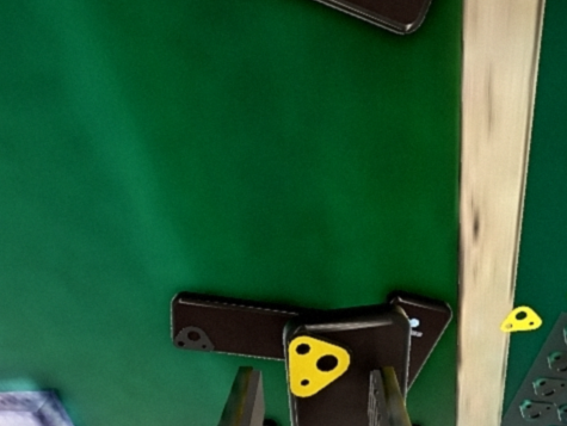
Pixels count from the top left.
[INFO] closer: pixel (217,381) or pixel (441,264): Pixel (441,264)
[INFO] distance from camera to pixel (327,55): 17.0 cm
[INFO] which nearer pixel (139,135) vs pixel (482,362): Pixel (139,135)
